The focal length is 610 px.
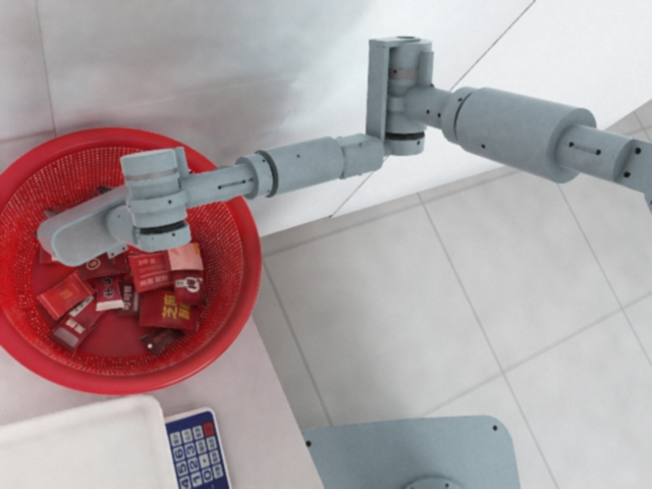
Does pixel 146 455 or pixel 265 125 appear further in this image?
pixel 265 125

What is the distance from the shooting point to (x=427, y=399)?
1.81 meters

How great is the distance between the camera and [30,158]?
0.76m

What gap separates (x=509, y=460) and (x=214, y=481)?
2.895ft

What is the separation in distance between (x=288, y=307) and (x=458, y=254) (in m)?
0.63

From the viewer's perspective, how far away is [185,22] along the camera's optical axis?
0.68 metres

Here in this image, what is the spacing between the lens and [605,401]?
2.05 metres

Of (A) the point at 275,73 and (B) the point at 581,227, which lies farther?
(B) the point at 581,227

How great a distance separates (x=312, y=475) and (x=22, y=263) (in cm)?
49.7

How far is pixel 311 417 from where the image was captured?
1.67 metres

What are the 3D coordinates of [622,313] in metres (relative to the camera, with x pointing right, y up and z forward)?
(1.065, -0.247, 2.203)

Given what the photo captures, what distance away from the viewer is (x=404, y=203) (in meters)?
2.01

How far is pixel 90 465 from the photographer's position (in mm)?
695

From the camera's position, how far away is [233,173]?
63.7 cm

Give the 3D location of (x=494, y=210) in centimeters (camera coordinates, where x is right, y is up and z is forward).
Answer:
(58.7, 11.9, 214.1)

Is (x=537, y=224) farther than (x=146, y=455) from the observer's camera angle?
Yes

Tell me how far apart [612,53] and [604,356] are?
1.10m
